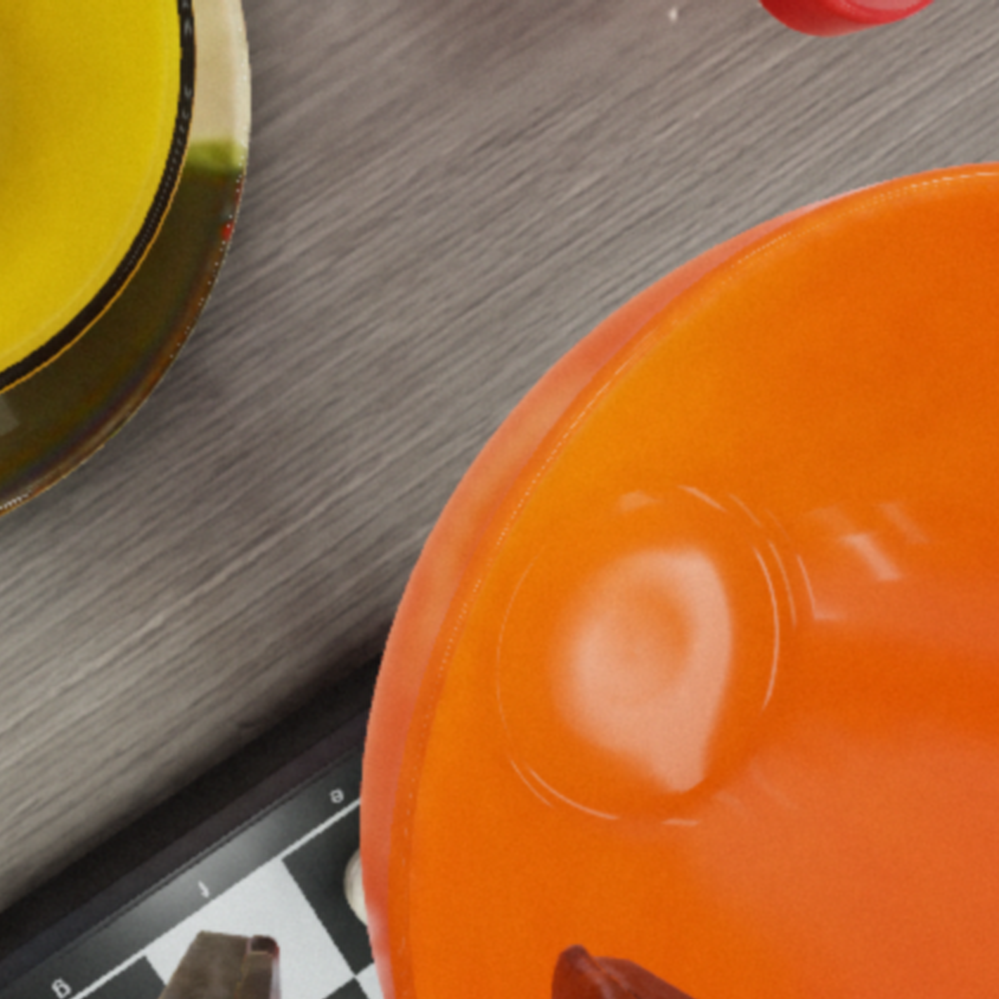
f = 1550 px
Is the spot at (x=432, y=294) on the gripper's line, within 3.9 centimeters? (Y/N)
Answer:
N
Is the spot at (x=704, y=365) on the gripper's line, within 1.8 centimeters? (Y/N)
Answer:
N
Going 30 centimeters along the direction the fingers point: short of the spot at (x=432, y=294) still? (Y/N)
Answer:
N
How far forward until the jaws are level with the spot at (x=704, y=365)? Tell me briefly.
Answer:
Around 6.6 centimeters forward.
